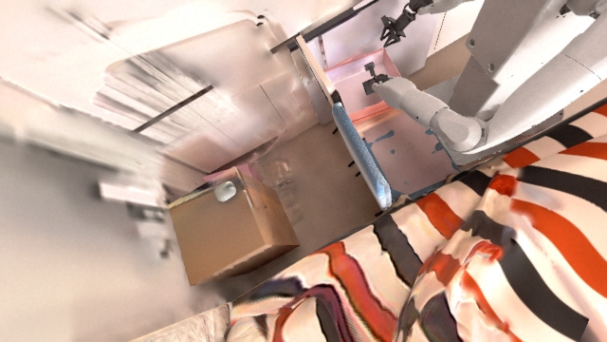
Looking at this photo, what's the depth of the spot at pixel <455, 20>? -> 158.5 centimetres
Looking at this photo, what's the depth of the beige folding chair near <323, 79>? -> 86.3 centimetres
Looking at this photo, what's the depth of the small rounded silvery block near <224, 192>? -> 110.5 centimetres
